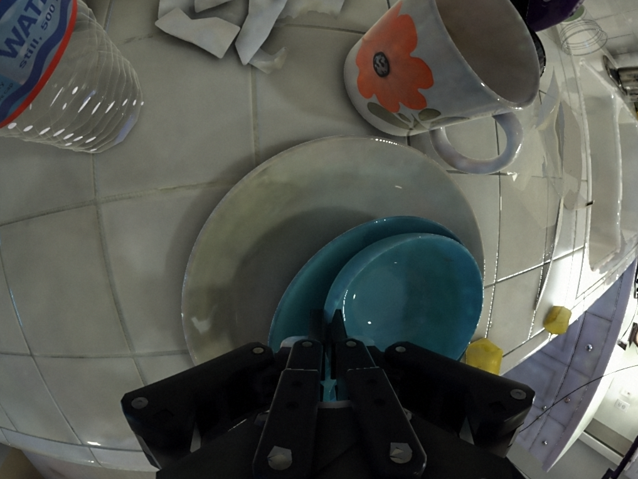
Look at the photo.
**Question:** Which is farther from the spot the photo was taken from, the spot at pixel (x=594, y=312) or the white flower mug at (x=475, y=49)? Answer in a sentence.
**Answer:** The spot at pixel (x=594, y=312) lies farther out.

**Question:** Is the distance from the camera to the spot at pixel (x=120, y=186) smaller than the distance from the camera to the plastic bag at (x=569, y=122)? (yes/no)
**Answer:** yes

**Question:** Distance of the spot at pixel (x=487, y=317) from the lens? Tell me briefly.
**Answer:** 10.0 inches.

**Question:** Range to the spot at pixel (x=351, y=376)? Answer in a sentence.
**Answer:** I'd estimate 3.0 inches.

